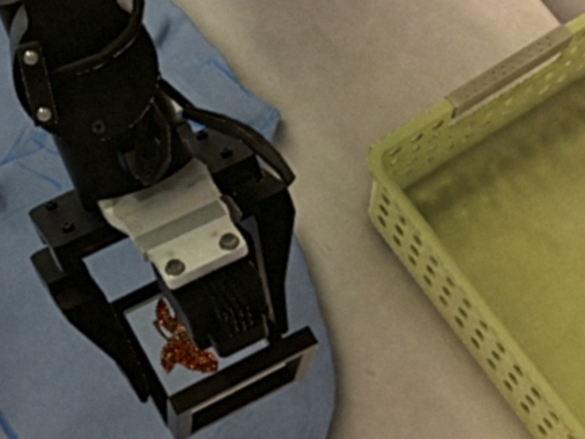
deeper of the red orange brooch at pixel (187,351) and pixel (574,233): pixel (574,233)
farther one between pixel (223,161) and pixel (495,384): pixel (495,384)
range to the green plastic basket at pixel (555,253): 84.4 centimeters
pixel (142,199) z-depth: 61.1 centimeters
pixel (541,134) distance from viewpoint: 87.4 centimeters
